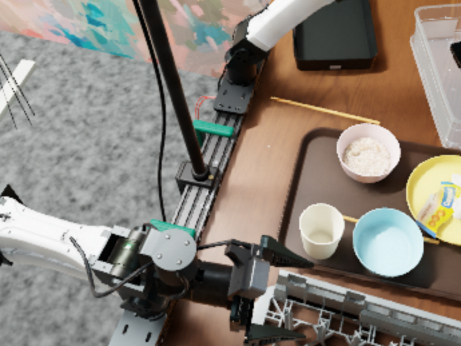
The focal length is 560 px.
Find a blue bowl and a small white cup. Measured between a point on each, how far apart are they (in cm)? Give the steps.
Blue bowl: pixel (400, 243), depth ≈ 99.8 cm
Small white cup: pixel (316, 239), depth ≈ 101.2 cm
Offset across the image ≈ 14.8 cm
Depth offset = 101.2 − 99.8 = 1.4 cm
Straight-line distance = √(offset across the image² + depth offset²) = √(14.8² + 1.4²) = 14.9 cm
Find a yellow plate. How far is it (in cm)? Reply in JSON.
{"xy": [420, 187], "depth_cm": 106.9}
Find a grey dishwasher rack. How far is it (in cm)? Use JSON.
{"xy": [417, 326], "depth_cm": 86.7}
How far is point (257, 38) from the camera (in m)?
1.062
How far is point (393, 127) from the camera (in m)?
1.164
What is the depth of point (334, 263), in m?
0.987
